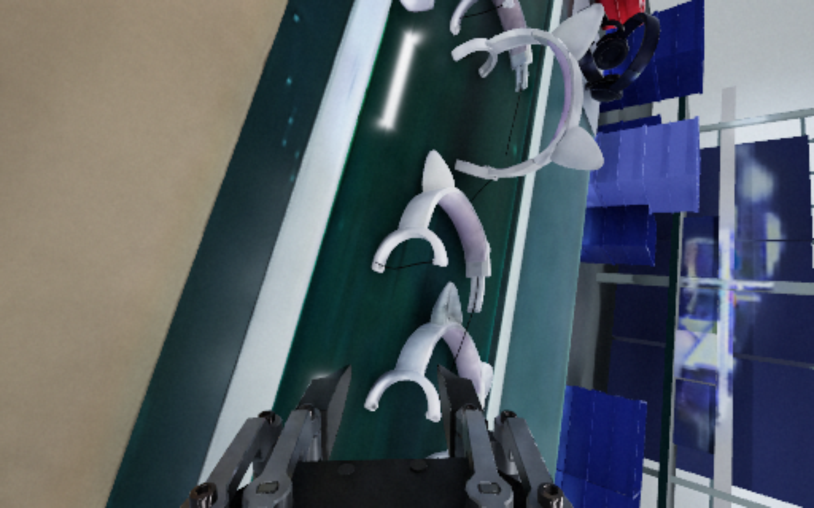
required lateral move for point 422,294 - Right.
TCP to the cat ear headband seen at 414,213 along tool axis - 15.0 cm.
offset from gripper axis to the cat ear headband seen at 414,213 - Right by 1.3 cm / up by 8.3 cm.
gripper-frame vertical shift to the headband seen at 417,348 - Down by 4.2 cm.
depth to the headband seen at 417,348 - 34.7 cm.
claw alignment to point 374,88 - Left by 2.3 cm / up by 19.6 cm.
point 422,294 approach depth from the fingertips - 20.1 cm.
